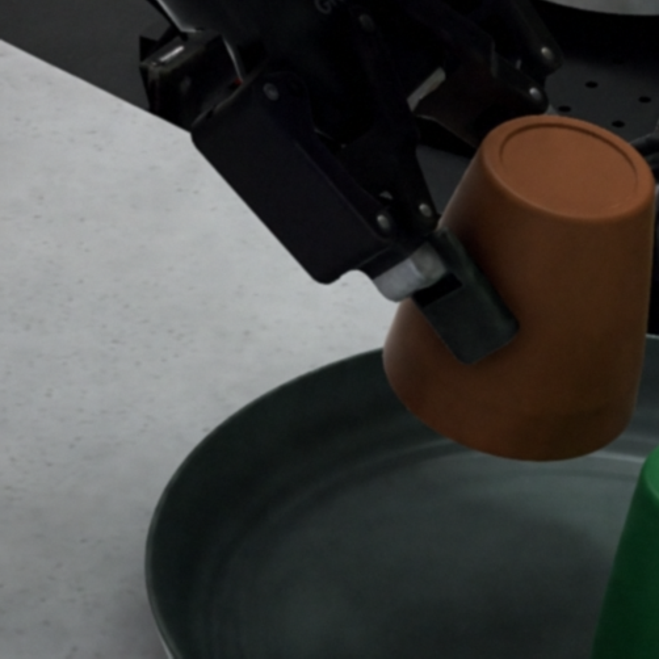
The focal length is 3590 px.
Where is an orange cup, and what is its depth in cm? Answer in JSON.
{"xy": [573, 353], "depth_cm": 102.2}
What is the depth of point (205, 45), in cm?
145.7
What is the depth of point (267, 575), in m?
1.081
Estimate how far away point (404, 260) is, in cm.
99.8
